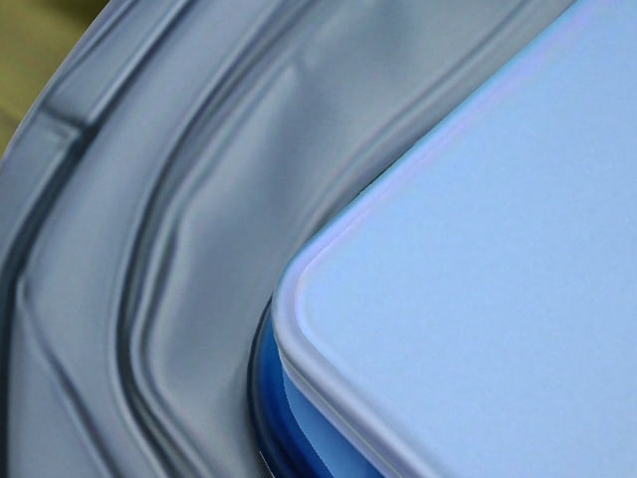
Question: How much distance separates the camera from the spot at pixel (x=142, y=261) in mm?
Answer: Measured from the camera, the spot at pixel (x=142, y=261) is 574 mm away.

Question: Please tell me the depth of the spot at pixel (x=361, y=149) as seen from the camera. (Unit: mm)
Answer: The camera sees the spot at pixel (x=361, y=149) at a depth of 585 mm.

Question: Between the spot at pixel (x=361, y=149) and the spot at pixel (x=84, y=310), what's the distance in mm?
Answer: Measured in 3D, the distance from the spot at pixel (x=361, y=149) to the spot at pixel (x=84, y=310) is 78 mm.

Question: So how far away from us is the spot at pixel (x=84, y=310) in this picture in mm?
Answer: The spot at pixel (x=84, y=310) is at a depth of 572 mm.

Question: How far back from the lens is the spot at pixel (x=366, y=158) in mm?
Answer: The camera sees the spot at pixel (x=366, y=158) at a depth of 585 mm.

